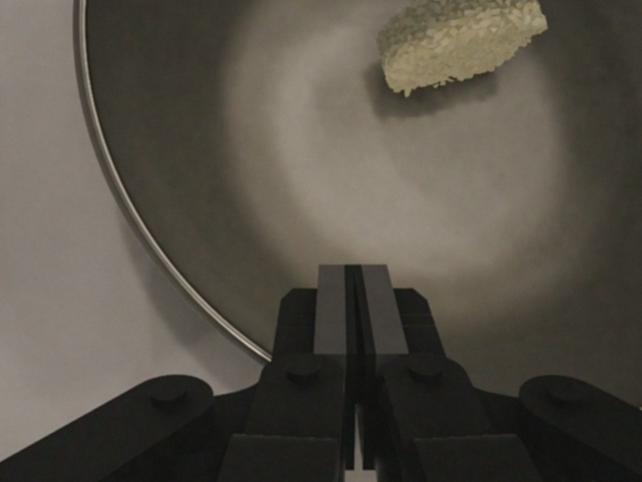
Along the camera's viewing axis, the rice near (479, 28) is 22.4 centimeters out.
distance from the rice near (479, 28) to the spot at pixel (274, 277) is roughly 10.4 centimeters
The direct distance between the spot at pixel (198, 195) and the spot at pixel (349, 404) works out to 13.6 centimeters.
